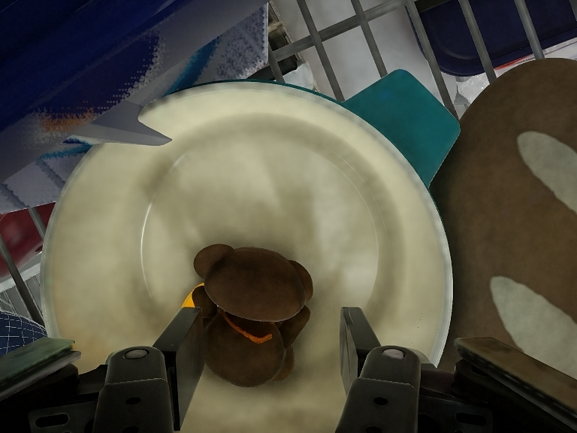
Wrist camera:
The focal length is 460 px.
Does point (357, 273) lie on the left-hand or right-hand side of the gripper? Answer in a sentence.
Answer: It's right for point (357, 273).
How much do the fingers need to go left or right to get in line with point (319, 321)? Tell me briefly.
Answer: 2 centimetres to the right, approximately.
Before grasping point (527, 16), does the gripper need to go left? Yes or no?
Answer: no
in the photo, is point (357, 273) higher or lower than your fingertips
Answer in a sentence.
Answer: In the photo, point (357, 273) appears higher than the fingertips.
